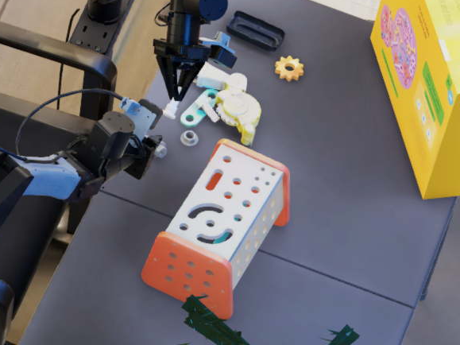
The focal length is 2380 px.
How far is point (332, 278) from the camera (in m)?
4.217
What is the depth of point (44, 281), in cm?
499.0
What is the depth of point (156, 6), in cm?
548.1
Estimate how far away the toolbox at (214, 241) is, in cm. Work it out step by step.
Real size ~ 29.2 cm
Opposite edges: (179, 300), (266, 156)
Size in the image = sqrt((266 - 179)**2 + (300 - 156)**2) = 168 px
Distance from the camera = focal length * real size / size in the image = 2380 * 29.2 / 168 = 413.7 cm
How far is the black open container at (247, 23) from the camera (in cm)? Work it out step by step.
Real size ~ 10.9 cm
Opposite edges: (231, 20), (281, 43)
Size in the image = sqrt((281 - 231)**2 + (43 - 20)**2) = 55 px
Distance from the camera = focal length * real size / size in the image = 2380 * 10.9 / 55 = 471.7 cm
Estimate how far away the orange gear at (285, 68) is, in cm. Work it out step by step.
Real size ~ 5.1 cm
Opposite edges: (275, 68), (302, 68)
Size in the image = 302 - 275 = 27 px
Distance from the camera = focal length * real size / size in the image = 2380 * 5.1 / 27 = 449.6 cm
